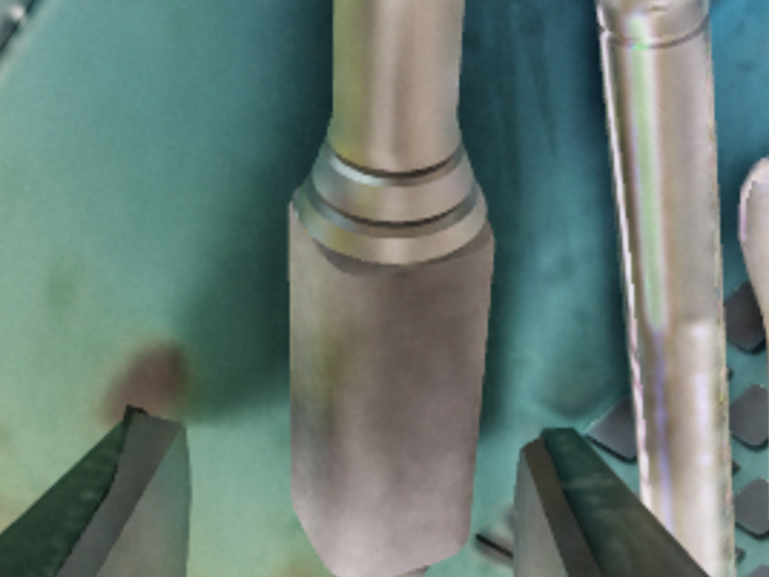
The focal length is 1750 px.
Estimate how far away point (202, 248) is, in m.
0.145
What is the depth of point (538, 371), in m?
0.152
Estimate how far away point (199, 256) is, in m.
0.145
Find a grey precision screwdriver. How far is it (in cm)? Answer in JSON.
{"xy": [426, 233], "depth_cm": 12.7}
